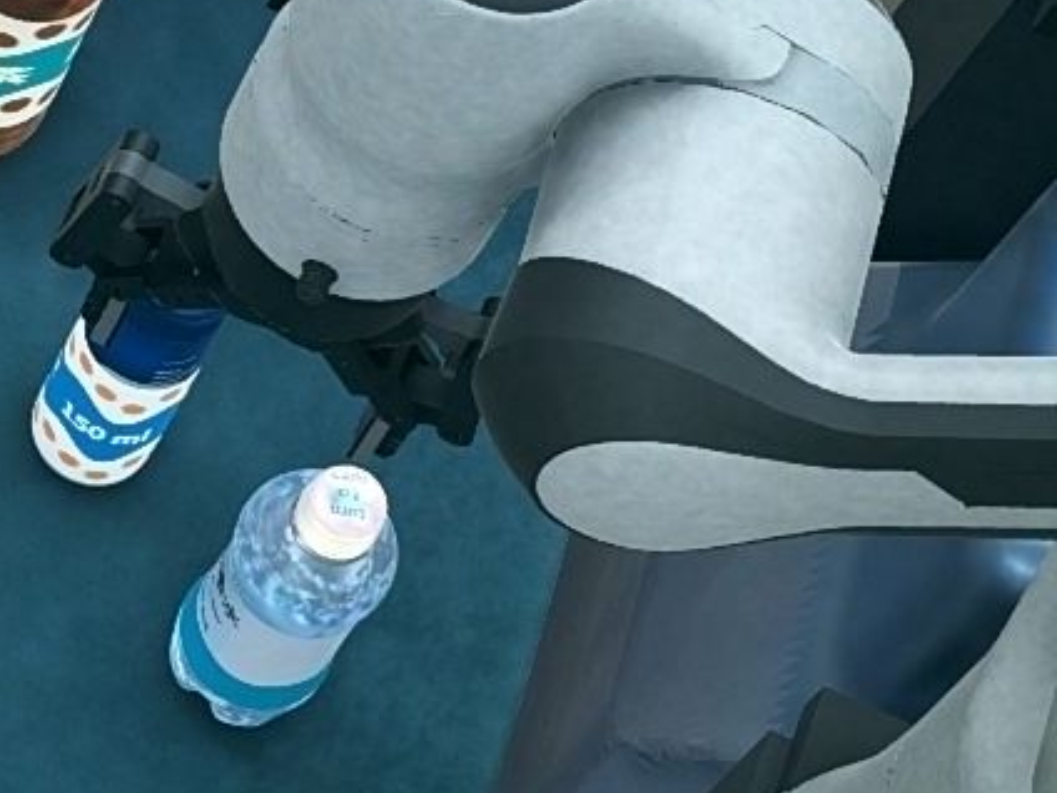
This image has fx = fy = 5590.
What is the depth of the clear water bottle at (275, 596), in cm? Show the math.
Real size ≈ 5.4 cm
Edge pixels: (219, 558), (341, 642)
Size in pixels = √((341 - 219)² + (642 - 558)²) = 148 px
Distance = focal length · real size / size in pixels = 5590 · 5.4 / 148 = 204.0 cm
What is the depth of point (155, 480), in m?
2.157
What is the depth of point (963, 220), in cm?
251.3
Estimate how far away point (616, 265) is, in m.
1.537
